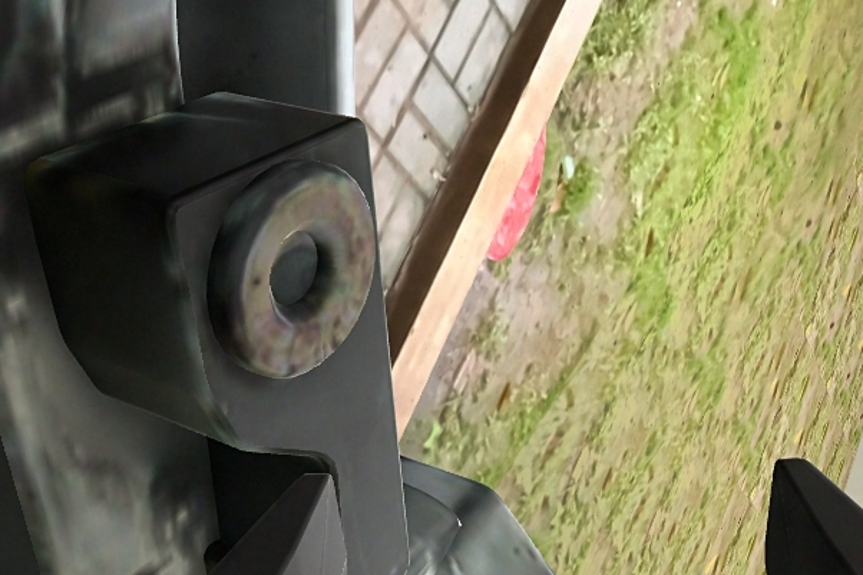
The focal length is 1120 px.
Operator: How far from the tips of my gripper is pixel (354, 519)?
Robot: 2.0 inches
